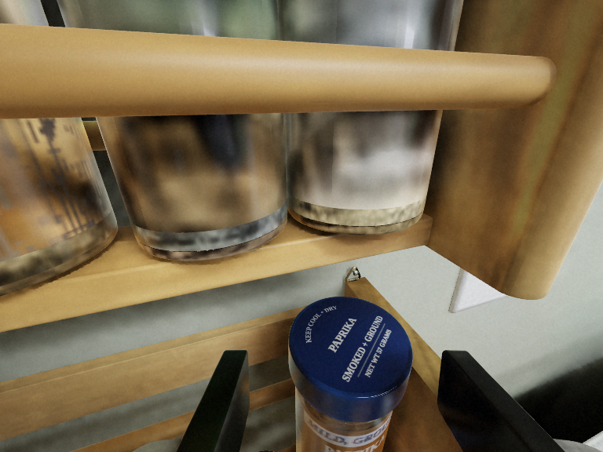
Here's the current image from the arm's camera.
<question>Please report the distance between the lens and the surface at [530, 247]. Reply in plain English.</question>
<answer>In camera coordinates, the surface at [530, 247] has a depth of 6.1 cm.</answer>
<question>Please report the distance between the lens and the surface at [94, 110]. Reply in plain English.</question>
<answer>In camera coordinates, the surface at [94, 110] has a depth of 3.2 cm.</answer>
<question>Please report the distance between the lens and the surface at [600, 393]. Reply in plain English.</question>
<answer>In camera coordinates, the surface at [600, 393] has a depth of 51.5 cm.</answer>
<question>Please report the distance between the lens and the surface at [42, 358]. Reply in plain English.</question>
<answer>In camera coordinates, the surface at [42, 358] has a depth of 12.5 cm.</answer>
